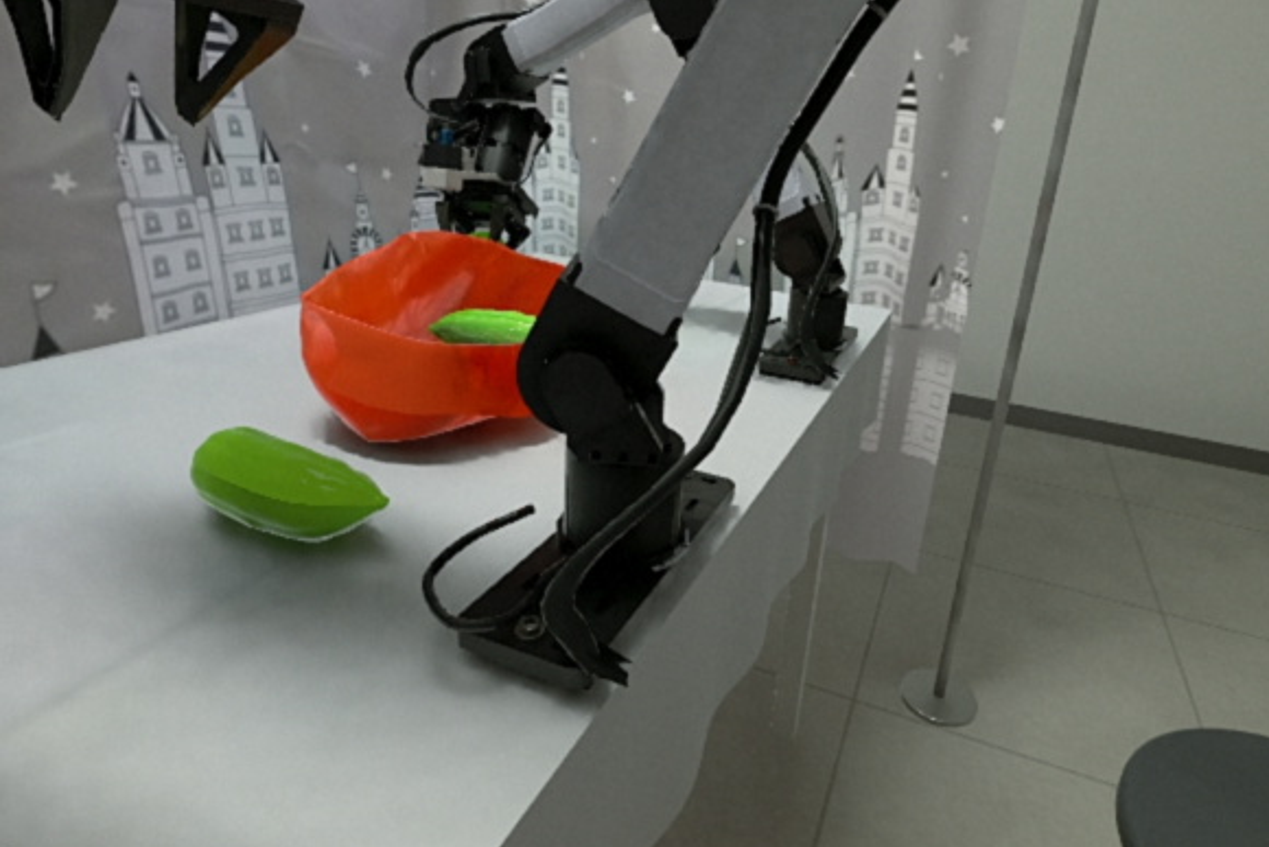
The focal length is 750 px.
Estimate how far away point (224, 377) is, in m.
0.631
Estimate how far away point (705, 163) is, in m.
0.326
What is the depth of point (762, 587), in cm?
55.0
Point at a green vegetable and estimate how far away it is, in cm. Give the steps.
Pixel: (224, 462)
Edge pixels: (271, 533), (302, 446)
Span in pixels = √((302 − 271)² + (533 − 446)²) = 92 px
Physical span ≈ 4.8 cm
Distance = focal length × physical span ÷ span in pixels = 750 × 4.8 ÷ 92 = 39.1 cm
